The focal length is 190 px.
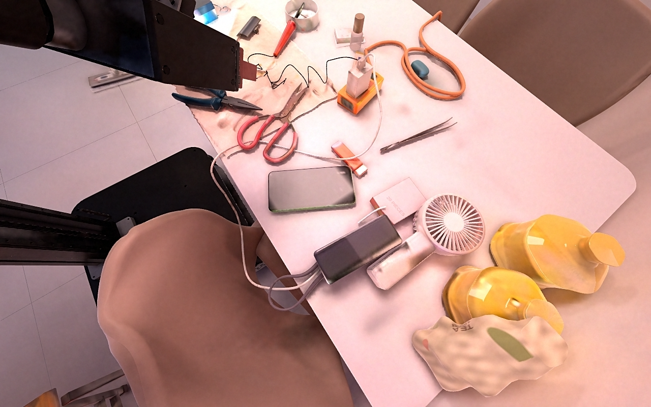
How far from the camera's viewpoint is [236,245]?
524 millimetres

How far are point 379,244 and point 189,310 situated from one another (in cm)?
34.5

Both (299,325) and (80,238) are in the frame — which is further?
(80,238)

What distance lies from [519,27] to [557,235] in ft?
2.418

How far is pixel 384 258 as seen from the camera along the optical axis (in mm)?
301

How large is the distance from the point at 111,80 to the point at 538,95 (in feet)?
8.003

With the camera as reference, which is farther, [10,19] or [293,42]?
[293,42]

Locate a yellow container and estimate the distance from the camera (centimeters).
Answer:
[574,265], 25.4 centimeters

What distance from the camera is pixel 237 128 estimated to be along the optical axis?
0.405 metres

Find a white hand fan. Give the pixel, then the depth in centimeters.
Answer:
(443, 223), 30.7 centimeters

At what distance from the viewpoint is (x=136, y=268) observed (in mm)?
285

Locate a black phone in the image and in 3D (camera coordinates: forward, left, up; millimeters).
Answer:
[305, 185], at (362, 38, 34)

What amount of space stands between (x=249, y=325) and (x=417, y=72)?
702 millimetres

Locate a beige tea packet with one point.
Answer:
[531, 353]

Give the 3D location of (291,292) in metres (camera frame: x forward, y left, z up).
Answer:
(0.599, 0.105, -0.277)

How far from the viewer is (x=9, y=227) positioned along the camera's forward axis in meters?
0.480

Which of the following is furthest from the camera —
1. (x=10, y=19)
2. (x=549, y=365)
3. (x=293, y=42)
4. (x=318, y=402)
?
(x=293, y=42)

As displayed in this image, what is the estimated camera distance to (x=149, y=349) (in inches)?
9.26

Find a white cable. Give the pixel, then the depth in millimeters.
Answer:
[373, 141], 353 millimeters

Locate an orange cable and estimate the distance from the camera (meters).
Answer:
[416,79], 0.450 meters

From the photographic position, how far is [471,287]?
0.265m

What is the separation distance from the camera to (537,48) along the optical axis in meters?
0.605

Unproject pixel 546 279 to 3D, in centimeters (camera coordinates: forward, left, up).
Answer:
(26.6, -30.4, -10.4)
